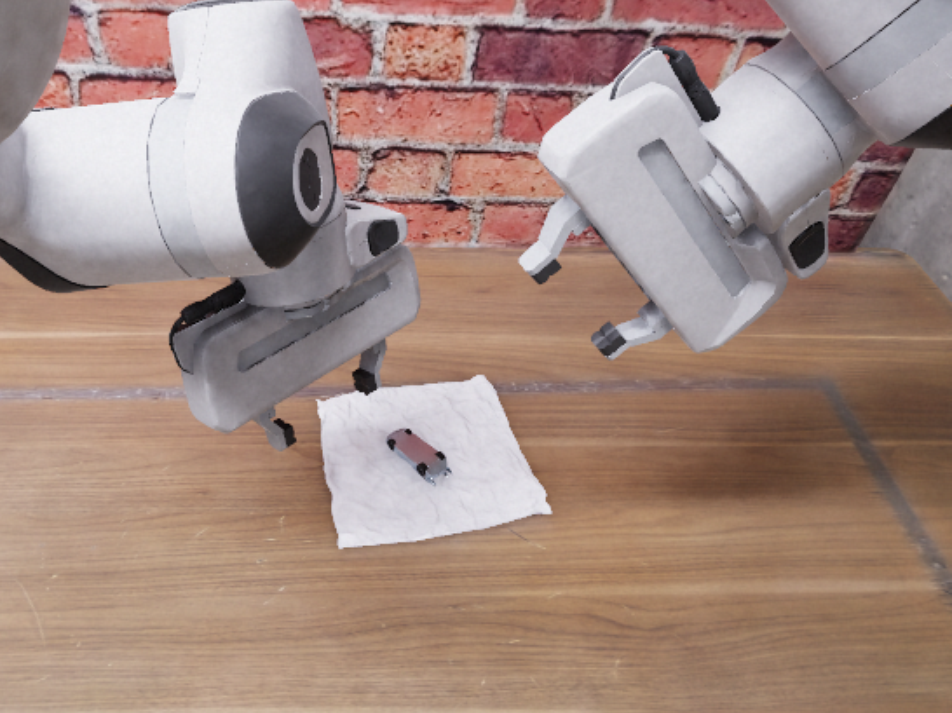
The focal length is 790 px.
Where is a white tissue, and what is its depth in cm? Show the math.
Location: (489, 448)
Edges: (326, 476), (517, 442)
Apparent span = sqrt((517 - 326)^2 + (476 - 442)^2) = 194 px
Physical span: about 19.6 cm
Distance from the camera = focal length * physical span / apparent span = 790 * 19.6 / 194 = 79.8 cm
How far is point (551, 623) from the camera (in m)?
0.668
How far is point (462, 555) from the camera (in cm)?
71.2
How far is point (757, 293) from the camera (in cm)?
51.9
